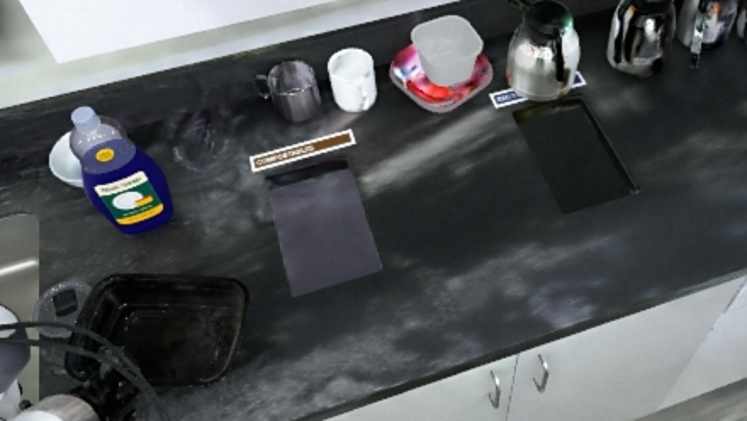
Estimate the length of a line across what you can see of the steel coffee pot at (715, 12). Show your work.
Actual size ~ 9.7 cm
Edges: (681, 10), (733, 22)
Size in pixels = sqrt((733 - 681)**2 + (22 - 10)**2) = 53 px
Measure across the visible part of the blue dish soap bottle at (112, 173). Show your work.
Actual size ~ 11.0 cm
Edges: (88, 197), (140, 147)
Size in pixels = sqrt((140 - 88)**2 + (197 - 147)**2) = 72 px
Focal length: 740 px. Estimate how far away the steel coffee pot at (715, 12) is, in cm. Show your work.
Distance = focal length * actual size / size in pixels = 740 * 9.7 / 53 = 135.4 cm
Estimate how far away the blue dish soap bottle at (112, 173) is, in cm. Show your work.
Distance = focal length * actual size / size in pixels = 740 * 11.0 / 72 = 113.1 cm
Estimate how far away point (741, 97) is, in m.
1.363
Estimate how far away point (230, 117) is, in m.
1.333
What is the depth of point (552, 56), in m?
1.268
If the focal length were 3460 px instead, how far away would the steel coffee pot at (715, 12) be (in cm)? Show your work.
Distance = focal length * actual size / size in pixels = 3460 * 9.7 / 53 = 633.2 cm
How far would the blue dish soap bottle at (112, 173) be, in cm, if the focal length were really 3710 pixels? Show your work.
Distance = focal length * actual size / size in pixels = 3710 * 11.0 / 72 = 566.8 cm
